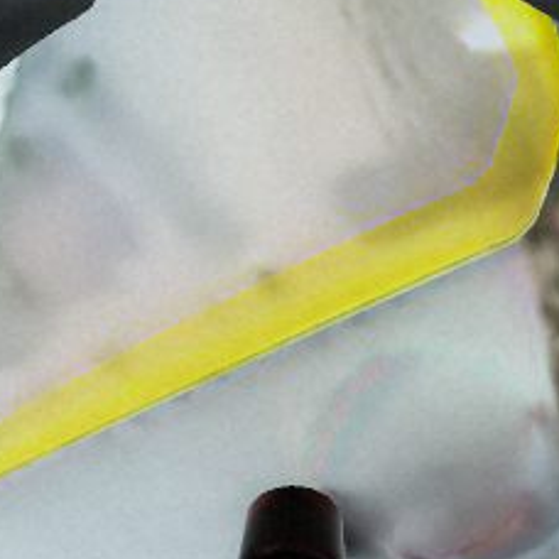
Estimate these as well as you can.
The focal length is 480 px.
How far is the point at column 84, row 427 to the point at column 128, row 315, in inches?
1.1
Would the point at column 84, row 427 be more than 6 inches from the camera in this shot? (Y/N)
N
is the camera less than 7.4 inches away from the point at column 38, row 106
(Y/N)
Y
dist the point at column 359, row 116 to the point at column 243, row 476, in inches?
3.7
The point at column 128, row 315 vs the point at column 243, row 476: is the first one nearer the camera? (Y/N)
Y
what depth is the point at column 359, row 116 at
Give it in inches.
3.2
Tell me how far into the scene the point at column 150, row 550 sits, measured from the camera. Give it in inches.
5.0
Estimate depth: the point at column 55, row 464. Give it in inches.
4.8
